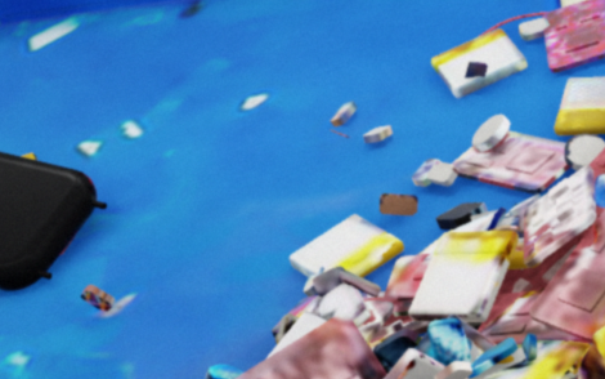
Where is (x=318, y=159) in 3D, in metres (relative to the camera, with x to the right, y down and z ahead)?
(0.004, -0.007, 0.600)

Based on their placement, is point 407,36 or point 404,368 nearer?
point 404,368

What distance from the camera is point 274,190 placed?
23.42 inches

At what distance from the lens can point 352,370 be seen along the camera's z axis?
19.60 inches

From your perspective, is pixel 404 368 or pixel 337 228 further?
pixel 337 228

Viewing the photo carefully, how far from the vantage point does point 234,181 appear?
0.605 meters

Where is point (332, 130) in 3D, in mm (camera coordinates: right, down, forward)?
(7, -14, 609)

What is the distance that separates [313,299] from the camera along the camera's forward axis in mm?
531

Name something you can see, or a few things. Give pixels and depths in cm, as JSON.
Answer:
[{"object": "battery", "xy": [455, 261], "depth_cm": 51.1}]

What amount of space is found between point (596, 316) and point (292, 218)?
114 mm

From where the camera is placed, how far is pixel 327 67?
0.637 metres

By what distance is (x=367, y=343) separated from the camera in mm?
500

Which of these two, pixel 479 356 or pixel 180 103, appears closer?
pixel 479 356

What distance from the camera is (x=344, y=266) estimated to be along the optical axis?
54.9 centimetres

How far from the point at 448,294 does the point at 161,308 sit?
0.282 ft

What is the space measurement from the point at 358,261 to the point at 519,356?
70 millimetres

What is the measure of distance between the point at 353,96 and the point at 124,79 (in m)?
0.079

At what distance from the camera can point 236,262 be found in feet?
1.881
